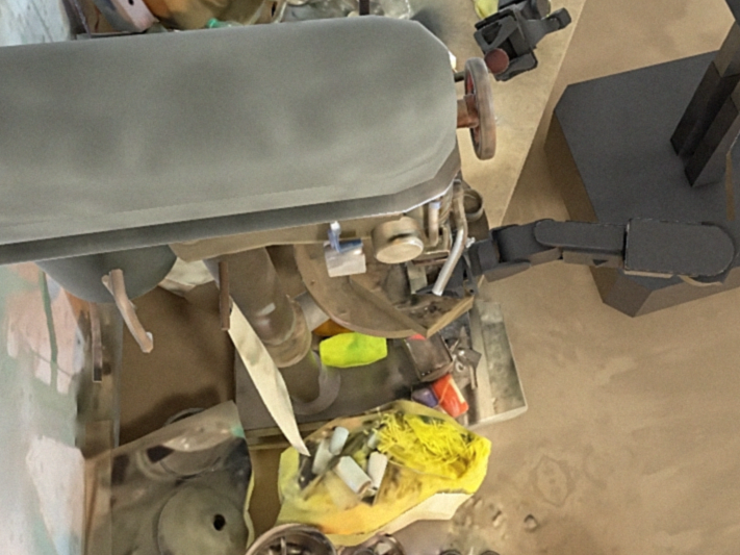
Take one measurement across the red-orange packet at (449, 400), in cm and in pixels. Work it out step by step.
True span ≈ 9.7 cm
Edges: (438, 378), (458, 415)
Span in the image = sqrt((458 - 438)^2 + (415 - 378)^2) = 42 px
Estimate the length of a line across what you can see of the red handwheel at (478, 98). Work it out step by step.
True span ≈ 13.7 cm
Edges: (472, 57), (487, 160)
Span in the image = sqrt((487 - 472)^2 + (160 - 57)^2) = 104 px
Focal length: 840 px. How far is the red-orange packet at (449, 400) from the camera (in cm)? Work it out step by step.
Depth = focal length * true span / span in the image = 840 * 9.7 / 42 = 194.0 cm
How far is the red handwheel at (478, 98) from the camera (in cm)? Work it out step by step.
Depth = focal length * true span / span in the image = 840 * 13.7 / 104 = 110.7 cm
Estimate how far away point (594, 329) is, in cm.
222.3
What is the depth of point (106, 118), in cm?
82.7
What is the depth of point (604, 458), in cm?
208.7
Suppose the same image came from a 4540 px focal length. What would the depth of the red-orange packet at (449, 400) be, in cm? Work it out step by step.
Depth = focal length * true span / span in the image = 4540 * 9.7 / 42 = 1048.5 cm
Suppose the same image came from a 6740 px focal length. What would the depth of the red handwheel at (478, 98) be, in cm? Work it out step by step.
Depth = focal length * true span / span in the image = 6740 * 13.7 / 104 = 887.9 cm
